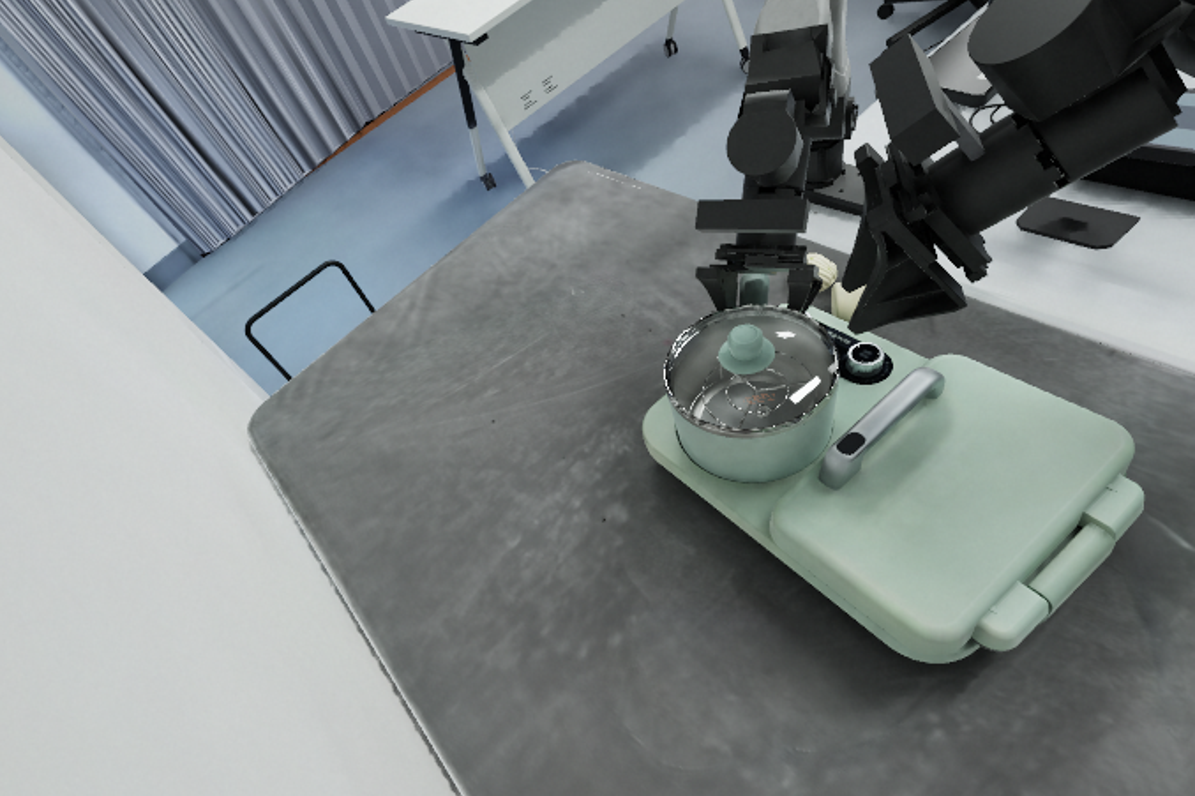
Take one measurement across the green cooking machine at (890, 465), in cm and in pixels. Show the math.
Physical size ≈ 26.0 cm
Opposite edges: (803, 576), (975, 360)
Size in pixels = √((975 − 803)² + (576 − 360)²) = 276 px
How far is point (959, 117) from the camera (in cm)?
37.6
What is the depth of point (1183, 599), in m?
0.492
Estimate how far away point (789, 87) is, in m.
0.572
